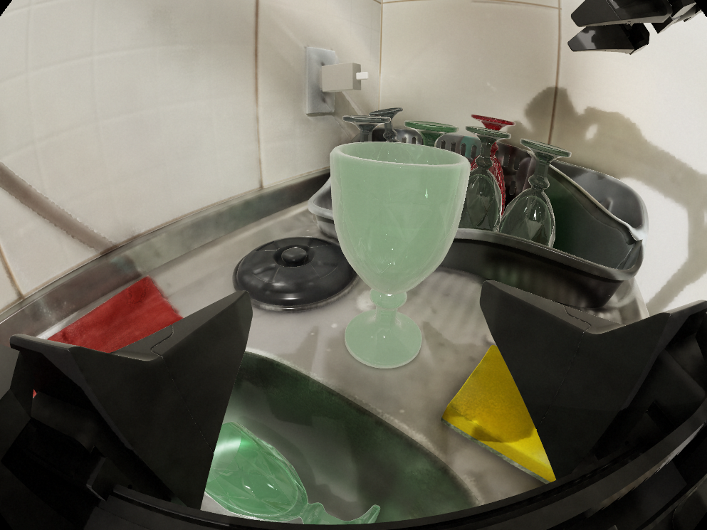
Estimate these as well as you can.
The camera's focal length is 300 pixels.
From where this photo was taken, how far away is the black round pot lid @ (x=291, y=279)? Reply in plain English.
It's 28.6 cm away.
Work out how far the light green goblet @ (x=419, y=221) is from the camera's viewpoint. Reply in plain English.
It's about 14.6 cm away.
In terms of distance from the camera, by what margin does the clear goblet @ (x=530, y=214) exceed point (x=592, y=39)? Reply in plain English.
My estimate is 13.3 cm.
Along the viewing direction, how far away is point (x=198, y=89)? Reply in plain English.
27.4 cm or so.
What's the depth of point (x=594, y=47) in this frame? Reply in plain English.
Point (x=594, y=47) sits about 16.5 cm away.
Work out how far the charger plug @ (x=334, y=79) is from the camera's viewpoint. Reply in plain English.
Looks like 39.8 cm.
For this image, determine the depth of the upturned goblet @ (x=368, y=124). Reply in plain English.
The upturned goblet @ (x=368, y=124) sits about 35.1 cm away.
